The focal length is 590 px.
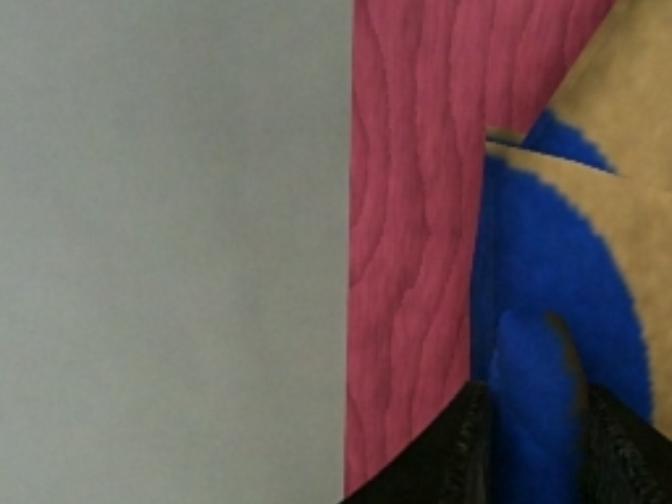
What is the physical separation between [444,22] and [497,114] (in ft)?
0.049

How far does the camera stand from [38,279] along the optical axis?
239 millimetres

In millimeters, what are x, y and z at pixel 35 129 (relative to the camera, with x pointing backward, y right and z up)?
(-218, -85, 37)

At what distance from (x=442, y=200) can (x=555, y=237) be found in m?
0.022

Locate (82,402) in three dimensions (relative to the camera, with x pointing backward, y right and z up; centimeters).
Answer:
(-25.7, -8.9, -5.8)

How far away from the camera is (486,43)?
84mm

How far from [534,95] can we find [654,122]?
19mm

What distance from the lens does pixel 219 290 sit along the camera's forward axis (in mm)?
226

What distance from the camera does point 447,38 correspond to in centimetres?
8.5

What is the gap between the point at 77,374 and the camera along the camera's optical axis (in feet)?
0.828

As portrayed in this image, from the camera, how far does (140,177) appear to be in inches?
8.51

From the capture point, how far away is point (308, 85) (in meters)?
0.192

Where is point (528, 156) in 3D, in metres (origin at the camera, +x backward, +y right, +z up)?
(-0.077, 0.027, 0.013)

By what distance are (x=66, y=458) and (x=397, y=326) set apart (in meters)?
0.211

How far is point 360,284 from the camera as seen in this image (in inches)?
4.06

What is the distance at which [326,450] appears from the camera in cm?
24.4
